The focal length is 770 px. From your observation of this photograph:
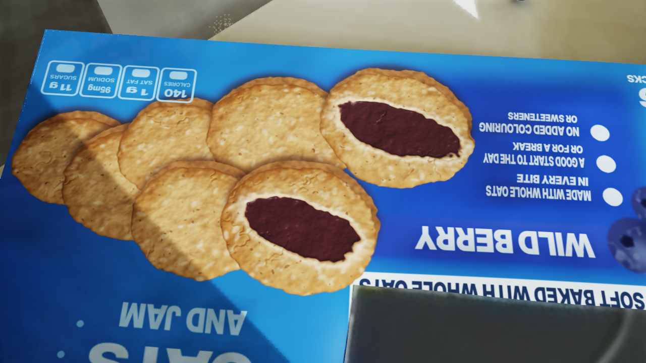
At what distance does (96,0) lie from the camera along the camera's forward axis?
0.530m

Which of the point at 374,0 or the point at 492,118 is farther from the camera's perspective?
the point at 374,0

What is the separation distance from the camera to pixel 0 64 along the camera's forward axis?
514mm

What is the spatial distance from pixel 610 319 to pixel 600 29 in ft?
0.485

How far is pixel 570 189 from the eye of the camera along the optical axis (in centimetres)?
21.3

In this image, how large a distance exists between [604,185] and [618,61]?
9.7 centimetres

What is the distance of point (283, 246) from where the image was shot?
20.1 cm

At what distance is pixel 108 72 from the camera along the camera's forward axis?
0.753 feet

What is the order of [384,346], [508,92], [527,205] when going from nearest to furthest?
[384,346], [527,205], [508,92]

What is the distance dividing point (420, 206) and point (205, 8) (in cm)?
116.9

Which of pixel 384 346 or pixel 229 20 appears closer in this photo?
pixel 384 346

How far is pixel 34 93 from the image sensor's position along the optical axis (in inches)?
8.81

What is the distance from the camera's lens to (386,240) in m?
0.202

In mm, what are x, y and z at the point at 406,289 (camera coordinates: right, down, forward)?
(21, 27, 194)

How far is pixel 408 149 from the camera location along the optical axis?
219 mm

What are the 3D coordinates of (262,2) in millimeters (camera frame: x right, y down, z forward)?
(-104, -308, 1327)

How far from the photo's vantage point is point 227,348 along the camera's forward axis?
18.7 centimetres

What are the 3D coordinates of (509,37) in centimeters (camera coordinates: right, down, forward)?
(7.2, -5.5, 29.7)

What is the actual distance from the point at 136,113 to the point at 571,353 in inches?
5.28

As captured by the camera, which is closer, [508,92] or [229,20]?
[508,92]

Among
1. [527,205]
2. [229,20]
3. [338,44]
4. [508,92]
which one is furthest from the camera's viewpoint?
[229,20]

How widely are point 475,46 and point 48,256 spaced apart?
6.89 inches

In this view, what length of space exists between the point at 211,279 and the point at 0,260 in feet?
0.176
